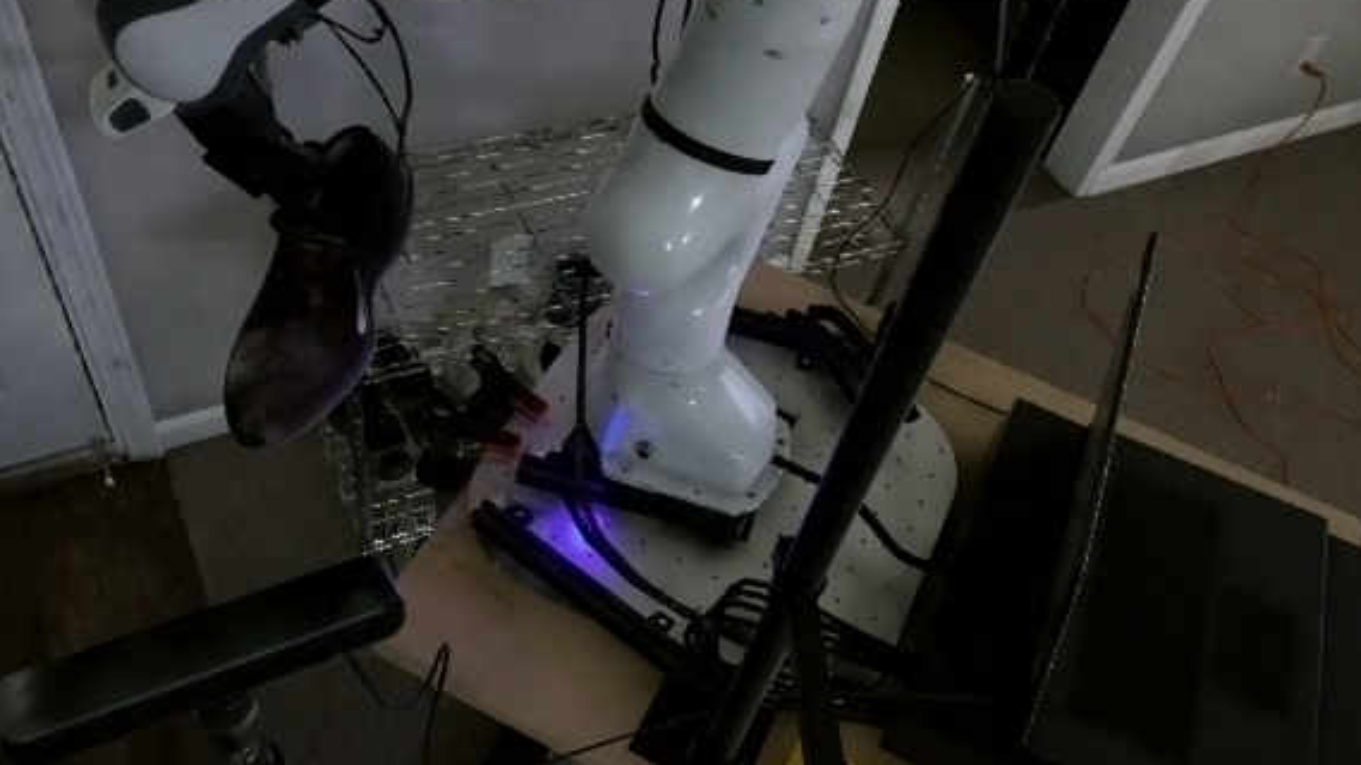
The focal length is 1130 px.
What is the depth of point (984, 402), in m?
1.345
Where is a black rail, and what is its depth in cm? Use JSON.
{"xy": [702, 680], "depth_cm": 104.4}
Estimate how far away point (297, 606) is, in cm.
51.9
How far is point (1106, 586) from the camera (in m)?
1.084
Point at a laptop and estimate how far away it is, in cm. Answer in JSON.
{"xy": [1213, 747], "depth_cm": 99.4}
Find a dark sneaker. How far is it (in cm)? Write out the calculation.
Location: (326, 355)
Edges: (293, 439), (381, 134)
Span in the image = sqrt((381 - 293)**2 + (439 - 134)**2) = 317 px
Real span ~ 29.1 cm
Distance = focal length * real span / span in the image = 1130 * 29.1 / 317 = 103.7 cm
